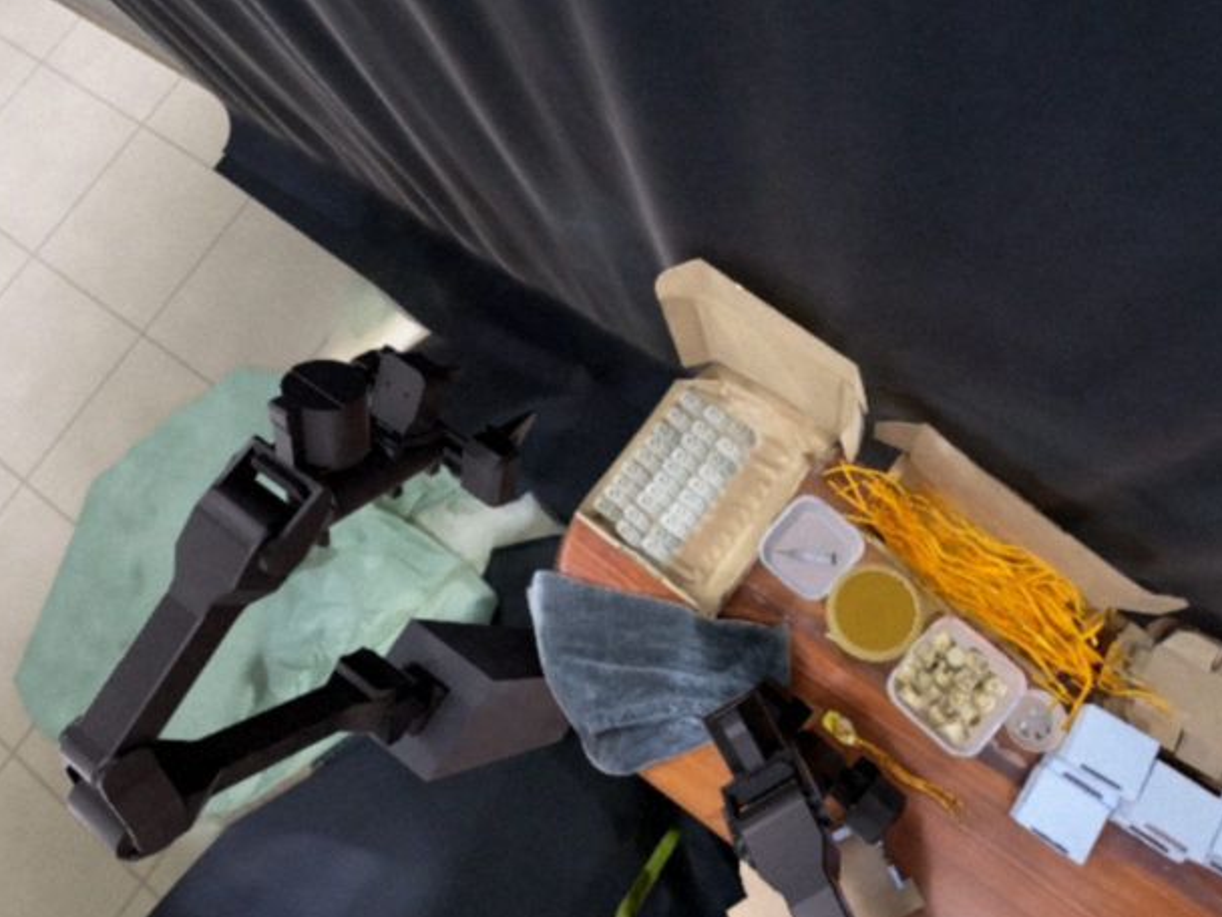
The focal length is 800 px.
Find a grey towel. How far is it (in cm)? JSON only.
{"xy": [616, 694], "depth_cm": 91.9}
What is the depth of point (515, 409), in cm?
161.8
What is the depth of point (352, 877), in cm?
143.1
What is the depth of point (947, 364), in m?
0.771
